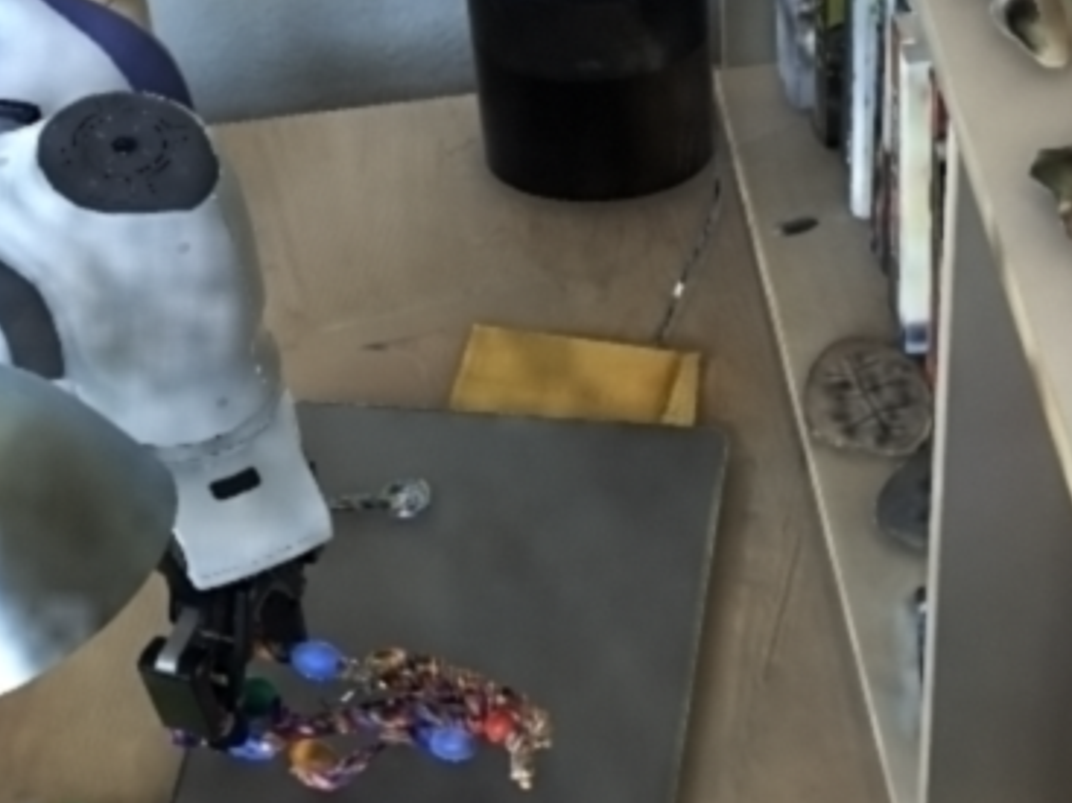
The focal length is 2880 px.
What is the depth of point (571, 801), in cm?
141.3
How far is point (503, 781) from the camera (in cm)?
142.2
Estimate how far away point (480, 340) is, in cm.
164.1
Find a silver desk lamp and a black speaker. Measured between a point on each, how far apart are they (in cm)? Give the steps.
Silver desk lamp: pixel (45, 497), depth ≈ 103.9 cm
Black speaker: pixel (614, 91), depth ≈ 165.6 cm
Gap across the image ≈ 30.2 cm
Depth gap = 165.6 - 103.9 = 61.7 cm
Distance = √(gap across the image² + depth gap²) = √(30.2² + 61.7²) = 68.7 cm
